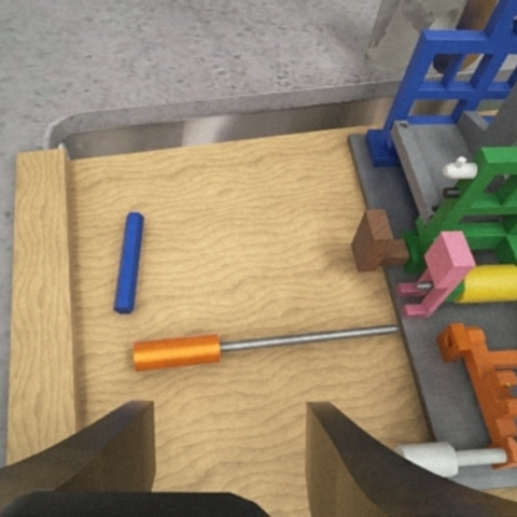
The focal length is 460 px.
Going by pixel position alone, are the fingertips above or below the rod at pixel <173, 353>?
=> below
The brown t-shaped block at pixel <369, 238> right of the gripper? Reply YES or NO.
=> YES
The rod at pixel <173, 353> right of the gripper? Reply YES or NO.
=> NO
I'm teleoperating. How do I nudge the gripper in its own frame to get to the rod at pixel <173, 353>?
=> left: 1.5 inches, down: 0.9 inches, forward: 5.3 inches
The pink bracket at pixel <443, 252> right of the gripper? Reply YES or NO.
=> YES
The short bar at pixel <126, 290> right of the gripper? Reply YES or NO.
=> NO
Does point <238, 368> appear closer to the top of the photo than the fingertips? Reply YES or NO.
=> YES
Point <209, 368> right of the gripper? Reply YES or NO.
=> NO
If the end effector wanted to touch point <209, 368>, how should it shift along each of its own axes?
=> left: 0.7 inches, down: 1.4 inches, forward: 5.8 inches
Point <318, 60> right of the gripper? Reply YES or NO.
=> YES
